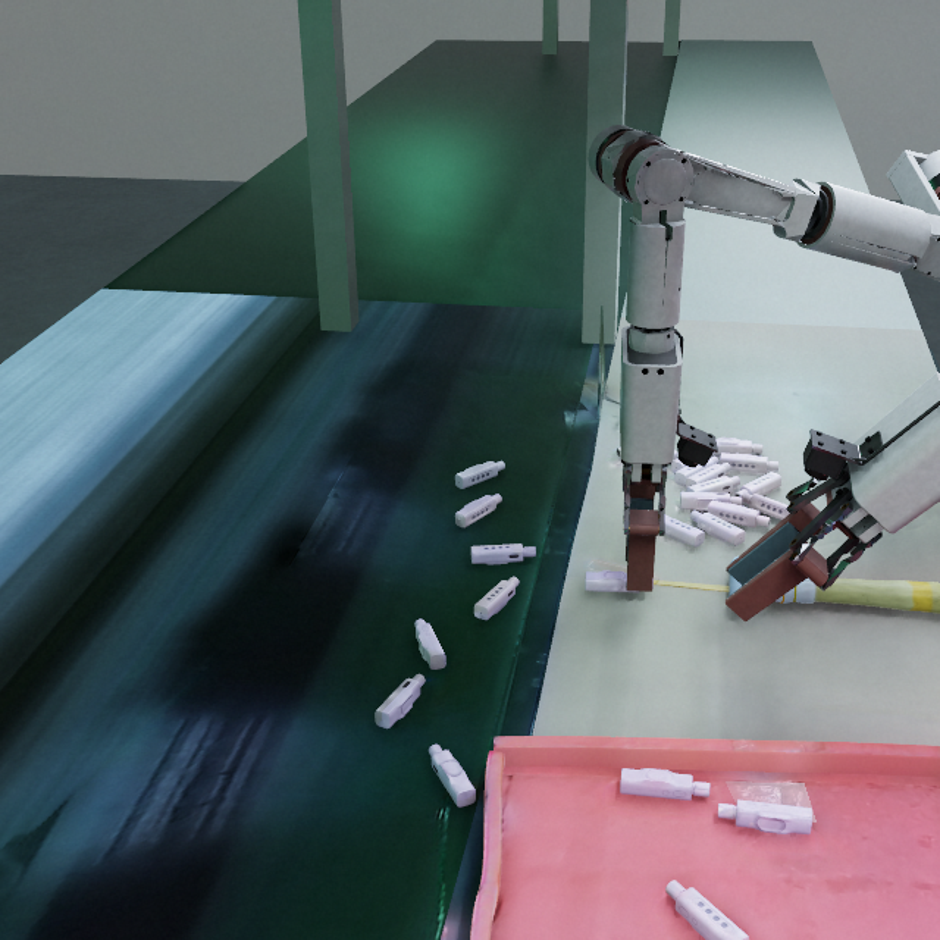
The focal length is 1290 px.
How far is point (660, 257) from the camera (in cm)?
93.1
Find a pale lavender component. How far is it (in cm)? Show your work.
Pixel: (764, 811)
Edges: (718, 812), (812, 822)
Span in the image = √((812 − 718)² + (822 − 812)²) = 95 px
Real span ≈ 5.6 cm
Distance from the camera = focal length × real span / span in the image = 1290 × 5.6 / 95 = 76.0 cm
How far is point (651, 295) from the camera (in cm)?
94.5
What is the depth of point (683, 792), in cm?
82.3
